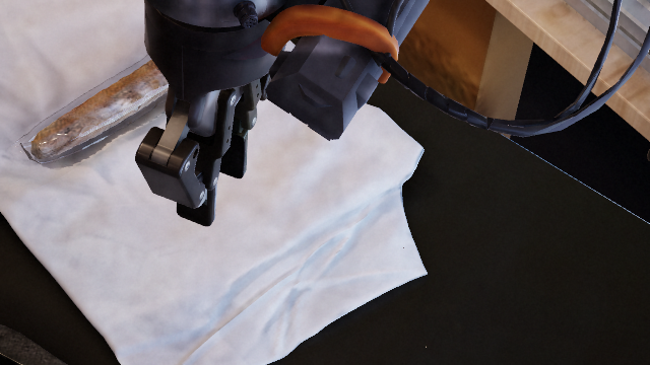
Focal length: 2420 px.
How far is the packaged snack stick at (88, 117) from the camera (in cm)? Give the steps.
True span ≈ 3.3 cm
Opposite edges: (76, 98), (102, 139)
Span in the image = √((102 − 76)² + (139 − 98)²) = 49 px
Distance = focal length × true span / span in the image = 2420 × 3.3 / 49 = 163.0 cm
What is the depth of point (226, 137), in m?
1.299
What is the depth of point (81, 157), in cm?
162.6
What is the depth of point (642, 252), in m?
1.637
